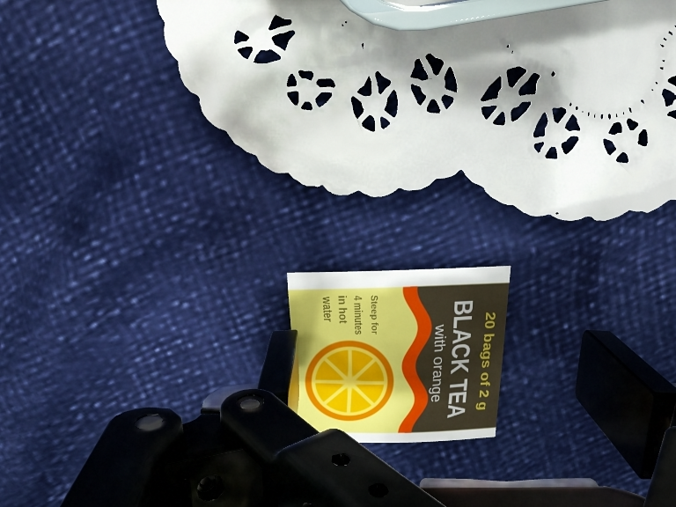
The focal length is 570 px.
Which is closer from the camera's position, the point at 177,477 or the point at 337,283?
the point at 177,477

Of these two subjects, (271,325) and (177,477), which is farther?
(271,325)

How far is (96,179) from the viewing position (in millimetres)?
153

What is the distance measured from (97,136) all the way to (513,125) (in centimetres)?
11.0

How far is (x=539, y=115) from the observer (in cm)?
14.6

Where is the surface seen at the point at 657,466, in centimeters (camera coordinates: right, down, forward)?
(5.0, 3.4, 9.0)

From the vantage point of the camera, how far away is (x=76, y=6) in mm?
144

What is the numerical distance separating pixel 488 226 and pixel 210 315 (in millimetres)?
85

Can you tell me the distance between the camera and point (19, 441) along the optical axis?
0.17 m

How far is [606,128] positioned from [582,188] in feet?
0.05

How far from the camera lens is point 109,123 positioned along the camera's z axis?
0.15 meters

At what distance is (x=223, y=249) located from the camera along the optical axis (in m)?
0.16

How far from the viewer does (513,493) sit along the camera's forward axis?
9.3 centimetres

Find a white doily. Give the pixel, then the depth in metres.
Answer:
[598, 79], 0.146 metres

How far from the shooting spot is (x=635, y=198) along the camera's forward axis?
0.480 ft

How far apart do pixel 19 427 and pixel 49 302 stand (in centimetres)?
4.2

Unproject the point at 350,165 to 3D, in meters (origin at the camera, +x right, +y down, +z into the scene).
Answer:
(0.003, -0.022, 0.143)

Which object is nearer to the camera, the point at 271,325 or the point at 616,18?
the point at 616,18
